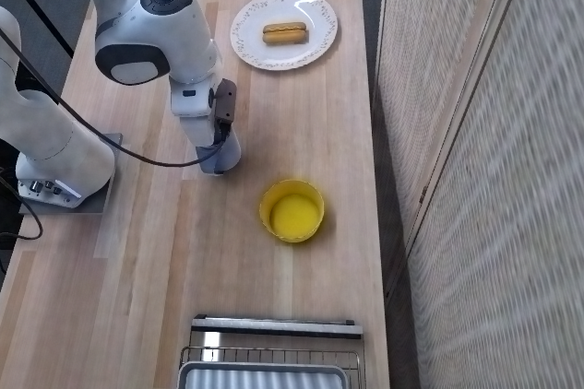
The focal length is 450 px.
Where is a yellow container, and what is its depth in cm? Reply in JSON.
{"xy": [297, 220], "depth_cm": 86.5}
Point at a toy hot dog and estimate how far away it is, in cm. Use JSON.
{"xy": [298, 35], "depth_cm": 105.0}
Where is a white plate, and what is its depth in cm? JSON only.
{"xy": [303, 53], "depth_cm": 104.7}
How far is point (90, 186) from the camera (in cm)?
95.0
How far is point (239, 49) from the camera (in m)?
1.077
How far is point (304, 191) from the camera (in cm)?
87.0
